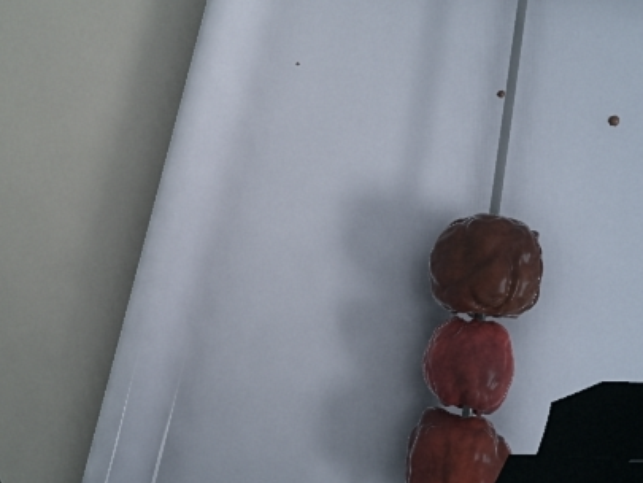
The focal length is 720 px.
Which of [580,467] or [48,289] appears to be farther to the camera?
[48,289]

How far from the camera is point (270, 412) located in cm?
19.3

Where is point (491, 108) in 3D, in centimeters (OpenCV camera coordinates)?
(4.8, -3.8, 21.7)

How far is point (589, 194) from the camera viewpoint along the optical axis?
21.2cm

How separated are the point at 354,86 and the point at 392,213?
40mm

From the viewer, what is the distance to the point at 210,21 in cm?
20.2

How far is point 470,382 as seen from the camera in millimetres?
174

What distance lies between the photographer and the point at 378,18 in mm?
222

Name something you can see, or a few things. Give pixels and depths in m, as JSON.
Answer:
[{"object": "dark red date", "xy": [485, 258], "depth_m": 0.180}]

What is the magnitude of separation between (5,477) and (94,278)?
0.059 m

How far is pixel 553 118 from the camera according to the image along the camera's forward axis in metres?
0.217

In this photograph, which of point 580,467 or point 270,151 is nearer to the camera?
point 580,467

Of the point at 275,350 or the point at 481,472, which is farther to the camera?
the point at 275,350

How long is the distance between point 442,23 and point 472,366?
106 millimetres

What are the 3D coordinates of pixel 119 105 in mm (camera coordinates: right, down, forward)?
(-60, -41, 214)

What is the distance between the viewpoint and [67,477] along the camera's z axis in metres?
0.188

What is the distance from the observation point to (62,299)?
199mm

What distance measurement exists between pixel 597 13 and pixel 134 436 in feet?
0.588
